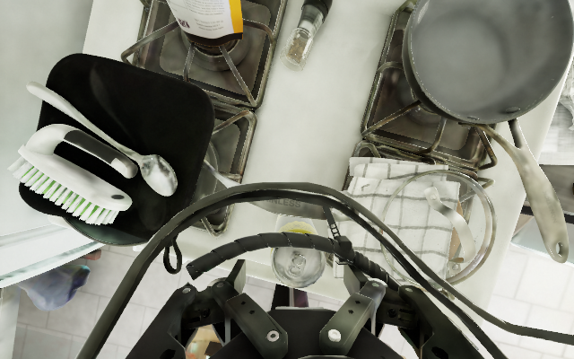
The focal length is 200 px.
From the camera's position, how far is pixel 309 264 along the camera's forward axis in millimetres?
191

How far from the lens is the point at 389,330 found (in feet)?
4.243

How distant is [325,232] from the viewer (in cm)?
33.5

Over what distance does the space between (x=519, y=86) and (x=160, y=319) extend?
0.469 metres

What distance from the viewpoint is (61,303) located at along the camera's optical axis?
117.4 cm

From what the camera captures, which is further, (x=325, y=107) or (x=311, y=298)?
(x=311, y=298)

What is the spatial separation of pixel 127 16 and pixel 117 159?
0.949 ft

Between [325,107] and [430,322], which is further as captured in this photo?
[325,107]

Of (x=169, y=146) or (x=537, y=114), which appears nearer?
(x=169, y=146)

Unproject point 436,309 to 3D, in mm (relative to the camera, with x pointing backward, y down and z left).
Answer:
(-103, 68, -79)

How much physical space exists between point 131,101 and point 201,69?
18.1 cm

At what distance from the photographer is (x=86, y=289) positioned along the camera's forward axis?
128.3 cm

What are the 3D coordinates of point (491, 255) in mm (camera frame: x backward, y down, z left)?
(-328, 127, -343)

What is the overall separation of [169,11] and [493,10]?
498 mm

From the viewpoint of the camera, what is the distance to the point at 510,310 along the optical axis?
1284 millimetres

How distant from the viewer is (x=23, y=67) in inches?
10.85

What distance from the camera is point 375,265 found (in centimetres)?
15.0
